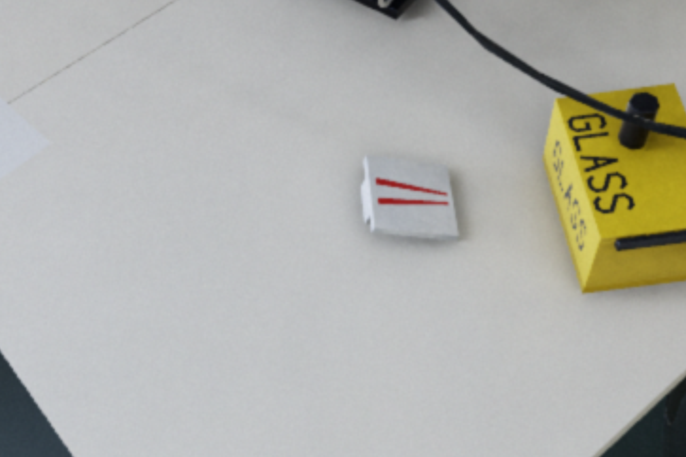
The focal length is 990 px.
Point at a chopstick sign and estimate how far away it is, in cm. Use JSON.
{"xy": [399, 208], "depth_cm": 54.4}
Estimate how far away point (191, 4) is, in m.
0.66
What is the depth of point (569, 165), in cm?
51.8
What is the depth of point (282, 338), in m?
0.52
